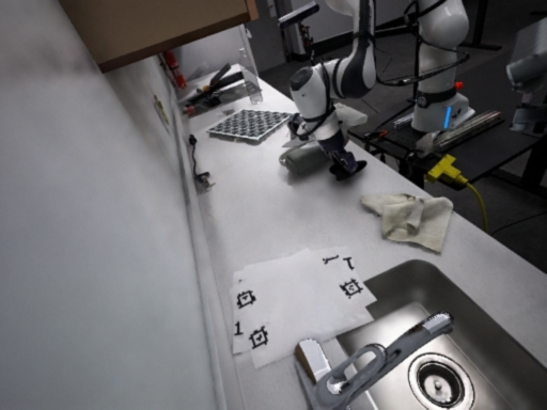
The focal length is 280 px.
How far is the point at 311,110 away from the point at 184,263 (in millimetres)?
481

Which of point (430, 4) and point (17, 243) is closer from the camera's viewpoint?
point (17, 243)

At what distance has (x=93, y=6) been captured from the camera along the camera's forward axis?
52.2 centimetres

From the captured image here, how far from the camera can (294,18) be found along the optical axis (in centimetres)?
114.2

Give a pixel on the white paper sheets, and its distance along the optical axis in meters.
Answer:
[271, 320], 0.617 meters

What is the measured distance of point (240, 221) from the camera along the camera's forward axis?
899 millimetres

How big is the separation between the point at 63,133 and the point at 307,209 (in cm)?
64.3

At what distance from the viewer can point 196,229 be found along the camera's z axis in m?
0.778

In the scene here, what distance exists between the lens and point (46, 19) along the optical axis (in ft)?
1.363

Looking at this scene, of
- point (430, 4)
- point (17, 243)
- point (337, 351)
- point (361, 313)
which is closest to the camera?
point (17, 243)

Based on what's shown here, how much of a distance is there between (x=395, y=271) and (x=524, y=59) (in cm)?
45.5

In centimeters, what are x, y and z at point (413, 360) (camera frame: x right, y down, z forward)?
(30.8, 34.1, 62.4)

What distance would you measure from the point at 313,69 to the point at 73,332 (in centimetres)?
69.1

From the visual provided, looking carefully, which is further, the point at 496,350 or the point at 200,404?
the point at 496,350

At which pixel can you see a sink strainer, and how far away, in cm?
(440,385), 58.9 cm

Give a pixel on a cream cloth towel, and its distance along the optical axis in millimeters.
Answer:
[413,210], 700 millimeters

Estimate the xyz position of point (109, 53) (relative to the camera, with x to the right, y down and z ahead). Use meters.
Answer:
(-0.326, -0.301, 0.566)

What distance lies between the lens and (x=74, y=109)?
0.379 m

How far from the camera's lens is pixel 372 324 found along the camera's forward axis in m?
0.705

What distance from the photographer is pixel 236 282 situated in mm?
720
